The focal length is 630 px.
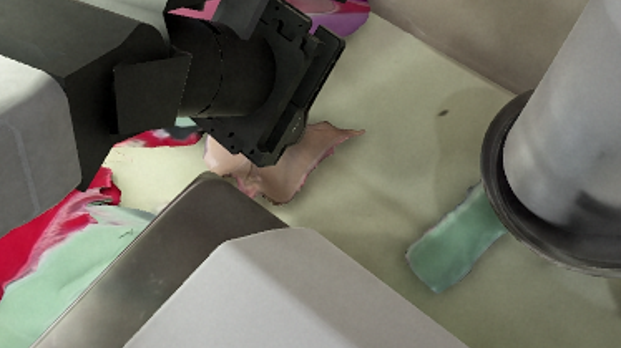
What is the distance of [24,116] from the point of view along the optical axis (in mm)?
203

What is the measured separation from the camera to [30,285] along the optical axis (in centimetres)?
45.1

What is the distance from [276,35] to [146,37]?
0.143 m

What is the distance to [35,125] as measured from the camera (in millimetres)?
207

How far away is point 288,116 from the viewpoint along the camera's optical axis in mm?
410

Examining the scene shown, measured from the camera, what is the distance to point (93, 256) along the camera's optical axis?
46.8 centimetres

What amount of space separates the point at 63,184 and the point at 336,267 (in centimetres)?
11.5

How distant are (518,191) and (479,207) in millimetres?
77

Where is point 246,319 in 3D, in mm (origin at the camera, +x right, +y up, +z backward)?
(-21, -49, -210)

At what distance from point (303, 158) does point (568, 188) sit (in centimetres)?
20.9

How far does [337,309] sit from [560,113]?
7.21 inches

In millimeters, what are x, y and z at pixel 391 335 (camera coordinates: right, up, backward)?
(29, -59, -232)

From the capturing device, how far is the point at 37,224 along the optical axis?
1.519ft

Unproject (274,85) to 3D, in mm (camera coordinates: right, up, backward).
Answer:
(-22, 55, -391)

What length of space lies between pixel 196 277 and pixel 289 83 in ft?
0.634

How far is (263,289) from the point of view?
21.5 centimetres

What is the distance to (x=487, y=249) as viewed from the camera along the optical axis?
478 mm

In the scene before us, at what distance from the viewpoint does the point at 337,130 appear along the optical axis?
20.75 inches
